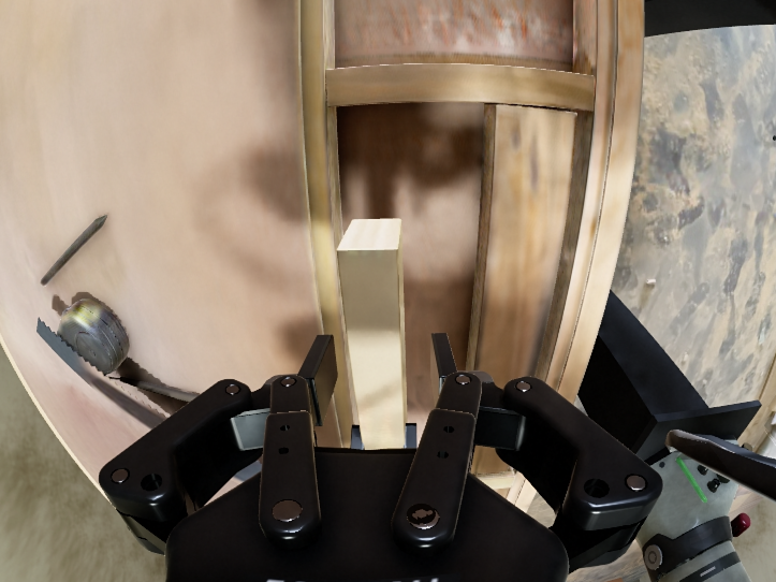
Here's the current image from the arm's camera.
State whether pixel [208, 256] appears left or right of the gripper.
In this image, pixel [208, 256] sits on the gripper's left.
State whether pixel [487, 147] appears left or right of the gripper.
In this image, pixel [487, 147] sits on the gripper's right.
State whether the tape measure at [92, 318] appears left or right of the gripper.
In this image, the tape measure at [92, 318] sits on the gripper's left.
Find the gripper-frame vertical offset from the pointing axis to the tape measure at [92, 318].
The TCP, moving up or down in gripper coordinates to center on the tape measure at [92, 318], needs to go 2.0 cm down.
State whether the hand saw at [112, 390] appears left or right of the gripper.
In this image, the hand saw at [112, 390] sits on the gripper's left.
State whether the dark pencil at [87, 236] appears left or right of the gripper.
In this image, the dark pencil at [87, 236] sits on the gripper's left.
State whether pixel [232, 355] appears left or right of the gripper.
In this image, pixel [232, 355] sits on the gripper's left.
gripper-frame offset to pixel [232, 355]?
The hand-frame displacement from the fingertips to pixel [232, 355] is 12.8 cm left, 5.9 cm down and 10.1 cm forward.
